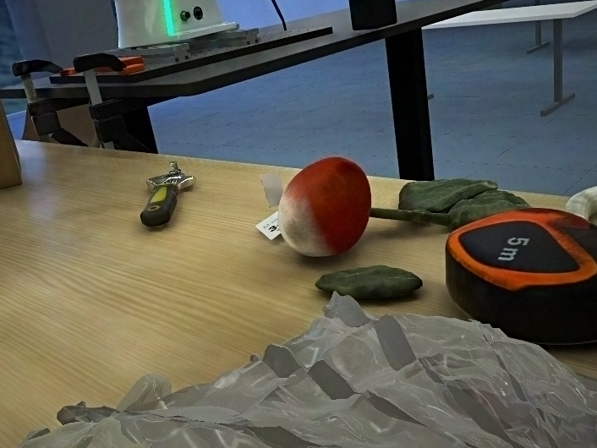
Operator: The plush radish at (334, 199): more than 20 centimetres from the lens or not? Reply YES or NO.
Robot: YES
Operator: The surface at (309, 288) vs the shifting spanner at (157, 216): is the first one nearer the camera? Reply YES or NO.
Robot: YES
Operator: Distance of the surface at (2, 389) from the lens?
Robot: 37.5 centimetres
Operator: Could you estimate how much farther the surface at (62, 133) is from the camera than the surface at (580, 361)?
Robot: 85.5 centimetres
